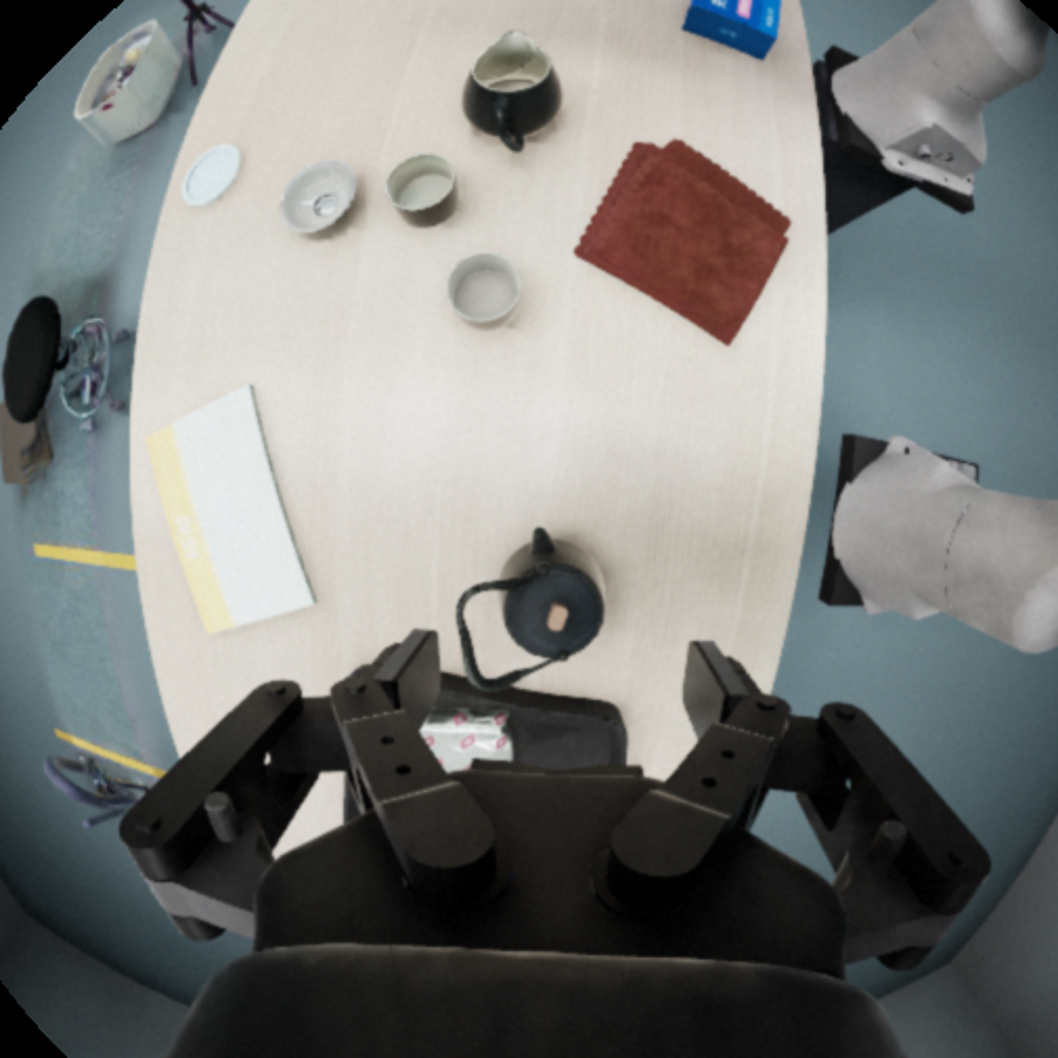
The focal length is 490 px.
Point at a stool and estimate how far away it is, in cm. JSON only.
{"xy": [55, 355], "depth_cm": 58.2}
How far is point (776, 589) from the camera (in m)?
0.46
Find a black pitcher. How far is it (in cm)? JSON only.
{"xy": [510, 101], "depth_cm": 27.1}
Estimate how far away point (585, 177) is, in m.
0.35
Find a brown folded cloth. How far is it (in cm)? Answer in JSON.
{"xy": [646, 149], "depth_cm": 34.1}
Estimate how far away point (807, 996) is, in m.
0.02
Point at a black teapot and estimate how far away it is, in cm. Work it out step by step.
Position in the image: (554, 614)
Endpoints: (514, 634), (594, 594)
Size in the image = √((594 - 514)² + (634 - 594)²) = 89 px
Real size ≈ 6.9 cm
Distance = focal length × real size / size in the image = 490 × 6.9 / 89 = 38.0 cm
